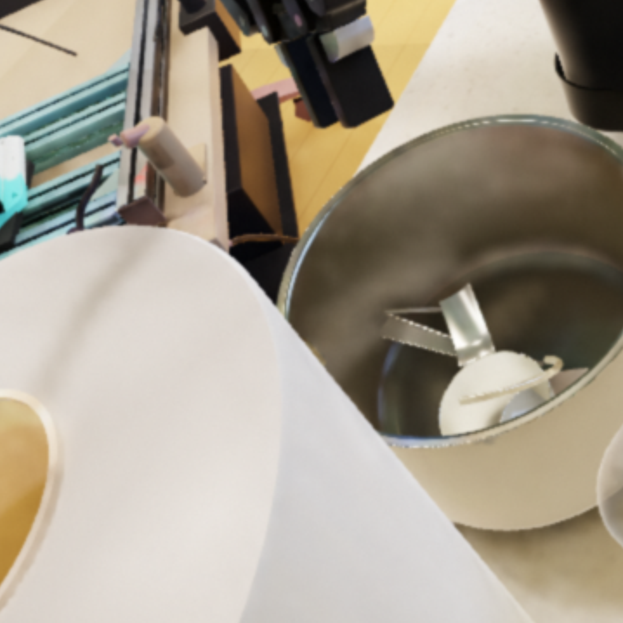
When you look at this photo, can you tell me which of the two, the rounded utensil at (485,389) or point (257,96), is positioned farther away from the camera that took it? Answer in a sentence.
Between the rounded utensil at (485,389) and point (257,96), the one lying at greater depth is point (257,96).
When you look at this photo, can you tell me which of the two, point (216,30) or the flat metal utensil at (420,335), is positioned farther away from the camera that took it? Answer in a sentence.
Between point (216,30) and the flat metal utensil at (420,335), the one lying at greater depth is point (216,30).
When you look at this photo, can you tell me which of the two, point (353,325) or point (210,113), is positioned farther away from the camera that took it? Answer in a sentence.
Between point (353,325) and point (210,113), the one lying at greater depth is point (210,113).
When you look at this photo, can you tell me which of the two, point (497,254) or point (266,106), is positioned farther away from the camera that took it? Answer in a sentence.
Between point (497,254) and point (266,106), the one lying at greater depth is point (266,106).
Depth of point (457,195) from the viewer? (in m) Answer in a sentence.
From the lens, point (457,195) is about 0.433 m away.
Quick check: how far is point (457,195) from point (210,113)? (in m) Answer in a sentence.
A straight line from point (457,195) to point (210,113) would be 0.677 m long.
